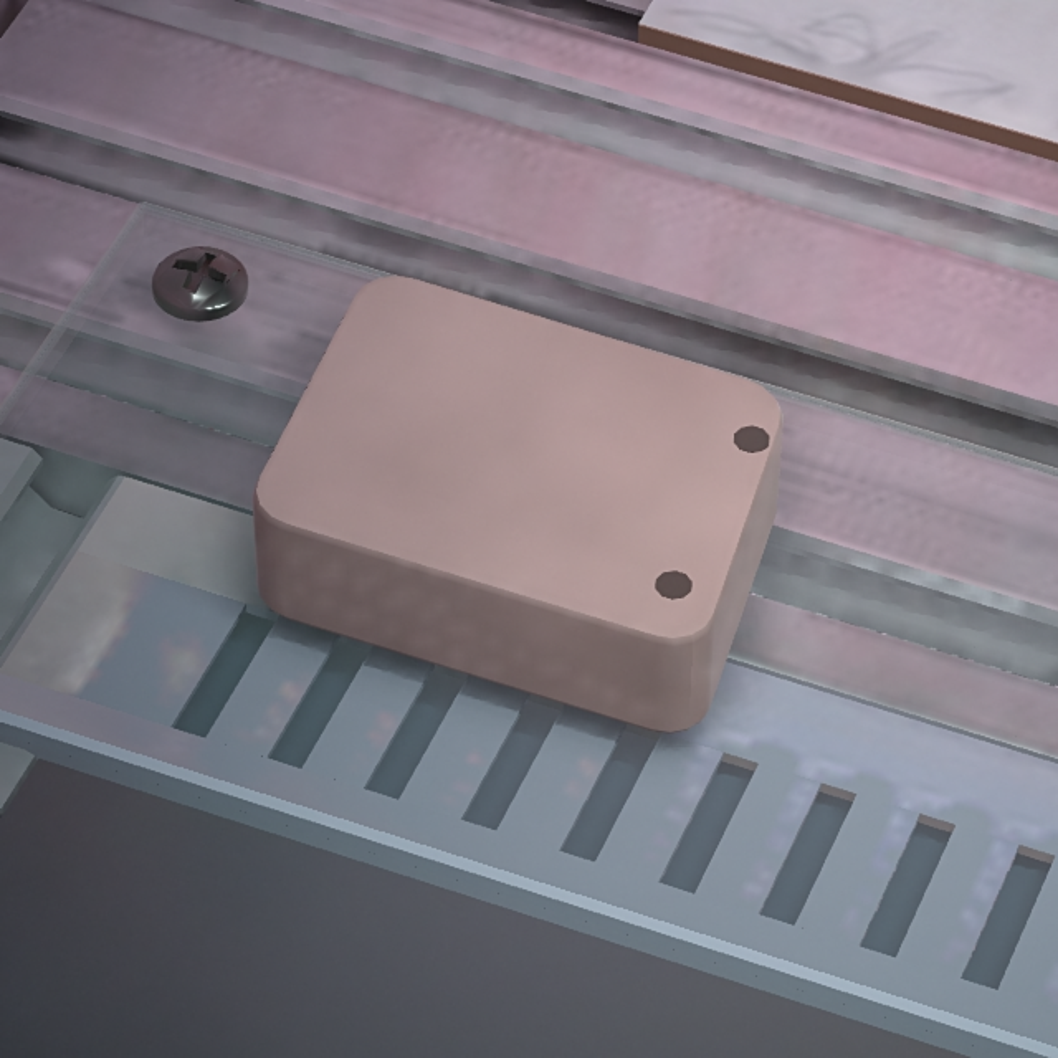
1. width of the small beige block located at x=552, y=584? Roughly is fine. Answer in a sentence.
For the small beige block located at x=552, y=584, the width is 5 cm.
